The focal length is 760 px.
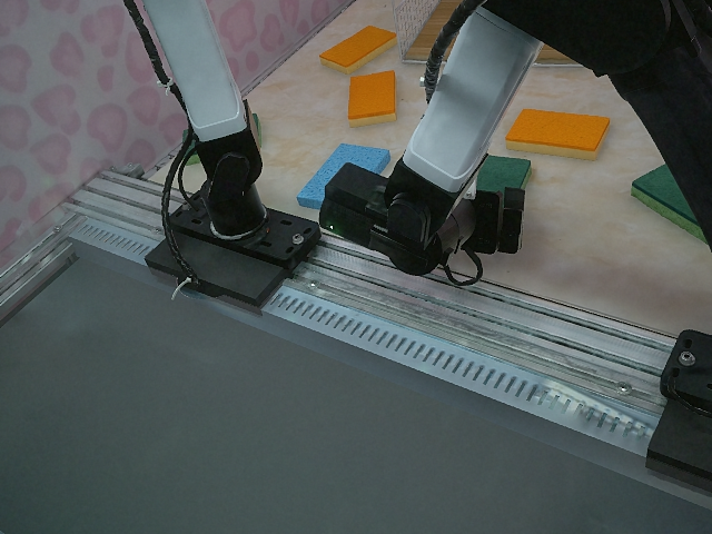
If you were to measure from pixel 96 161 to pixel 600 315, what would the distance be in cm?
74.9

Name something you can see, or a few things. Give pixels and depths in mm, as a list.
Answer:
- orange cleaning sponge (345, 61): 1193 mm

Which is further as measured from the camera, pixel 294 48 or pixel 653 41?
pixel 294 48

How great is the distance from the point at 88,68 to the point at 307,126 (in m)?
0.317

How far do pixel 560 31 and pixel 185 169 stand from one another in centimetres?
72.8

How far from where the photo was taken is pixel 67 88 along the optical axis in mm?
1053

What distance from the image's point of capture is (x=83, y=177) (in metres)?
1.109

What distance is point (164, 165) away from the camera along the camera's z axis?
1.139 meters

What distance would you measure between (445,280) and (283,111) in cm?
45.5

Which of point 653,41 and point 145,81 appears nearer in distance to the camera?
point 653,41

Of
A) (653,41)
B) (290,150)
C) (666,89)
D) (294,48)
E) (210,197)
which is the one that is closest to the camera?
(653,41)

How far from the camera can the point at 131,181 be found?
1.094 meters

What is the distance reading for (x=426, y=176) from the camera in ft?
2.052

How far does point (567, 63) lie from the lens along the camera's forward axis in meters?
1.084

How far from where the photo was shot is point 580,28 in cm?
45.4

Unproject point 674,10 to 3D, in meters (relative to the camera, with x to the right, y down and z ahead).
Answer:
(0.181, -0.145, 0.433)

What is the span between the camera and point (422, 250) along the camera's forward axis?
2.213ft

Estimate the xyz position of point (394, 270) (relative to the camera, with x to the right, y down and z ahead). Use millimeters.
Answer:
(43, 4, 855)
